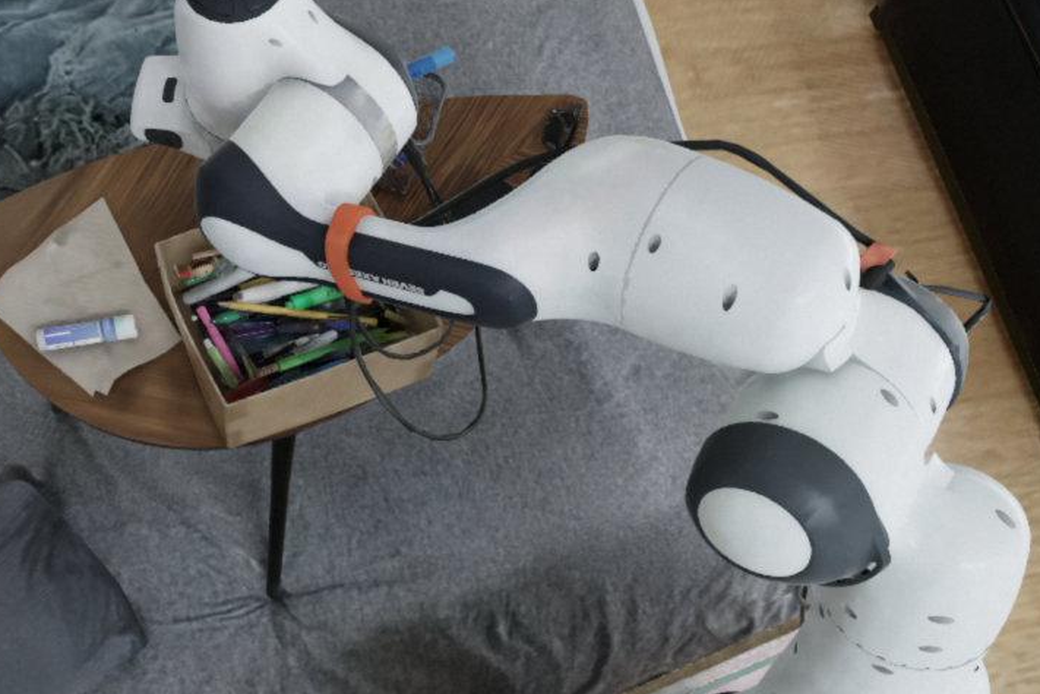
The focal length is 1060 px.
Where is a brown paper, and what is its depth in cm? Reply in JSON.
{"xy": [44, 281], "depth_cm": 114.9}
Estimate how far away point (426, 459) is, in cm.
161.0
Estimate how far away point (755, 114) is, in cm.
242.8
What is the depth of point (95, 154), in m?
1.65
